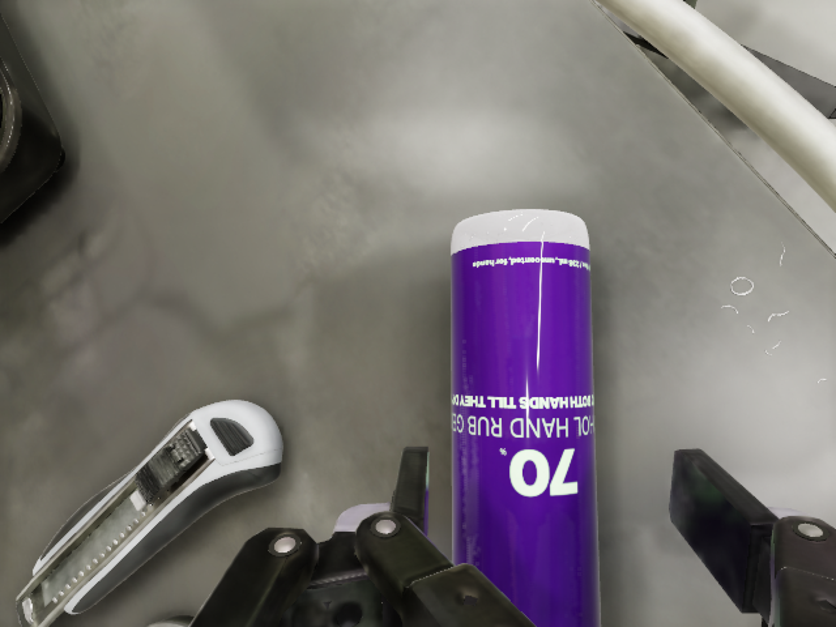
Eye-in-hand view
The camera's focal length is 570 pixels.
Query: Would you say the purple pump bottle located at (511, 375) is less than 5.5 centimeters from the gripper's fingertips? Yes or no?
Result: yes
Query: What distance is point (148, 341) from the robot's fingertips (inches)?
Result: roughly 8 inches
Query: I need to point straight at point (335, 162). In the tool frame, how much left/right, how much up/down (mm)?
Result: left by 76 millimeters / up by 91 millimeters
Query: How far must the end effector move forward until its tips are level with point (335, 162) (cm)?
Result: roughly 11 centimeters
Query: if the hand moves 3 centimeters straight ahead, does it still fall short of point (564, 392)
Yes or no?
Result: no
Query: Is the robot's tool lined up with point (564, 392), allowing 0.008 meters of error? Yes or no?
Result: no
